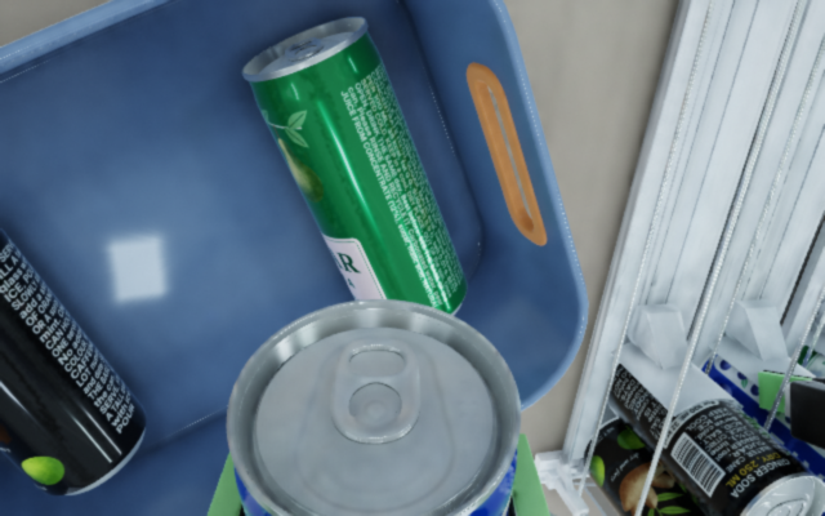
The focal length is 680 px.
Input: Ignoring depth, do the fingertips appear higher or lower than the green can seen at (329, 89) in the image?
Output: In the image, the fingertips appear lower than the green can seen at (329, 89).
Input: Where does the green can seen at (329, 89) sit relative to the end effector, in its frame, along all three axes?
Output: Seen from the gripper's frame, the fingertips reach the green can seen at (329, 89) by moving 20 mm left, 72 mm up and 116 mm forward.
